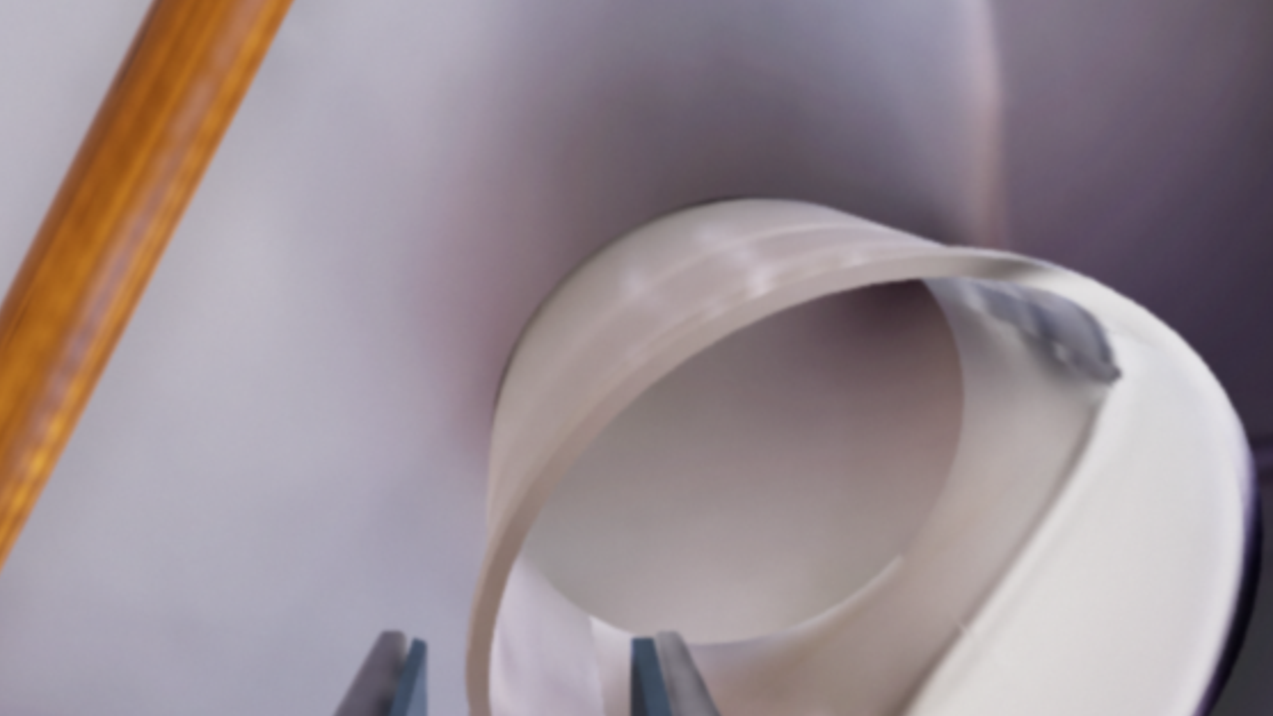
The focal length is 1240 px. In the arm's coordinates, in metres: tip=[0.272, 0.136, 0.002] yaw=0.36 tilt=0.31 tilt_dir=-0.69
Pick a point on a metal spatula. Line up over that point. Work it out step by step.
Metal spatula: at (177, 83)
Spot straight below the gripper: (495, 562)
Gap right in the picture ≈ -0.047 m
Gap up in the picture ≈ 0.074 m
Picture right, in the arm's axes = (cos(yaw), sin(yaw)) = (cos(0.36), sin(0.36)) = (0.936, 0.352)
Picture up, in the arm's axes = (-sin(yaw), cos(yaw)) = (-0.352, 0.936)
Move = gap right × picture right + gap up × picture up = -0.047 × (0.936, 0.352) + 0.074 × (-0.352, 0.936) = (-0.070, 0.053) m
New position = tip + move = (0.272, 0.136) + (-0.070, 0.053) = (0.202, 0.189) m
Length of the move = √((-0.070)² + 0.053²) = 0.088 m
Lined up to begin with (within 0.02 m)? 0.088 ≥ 0.02, so no
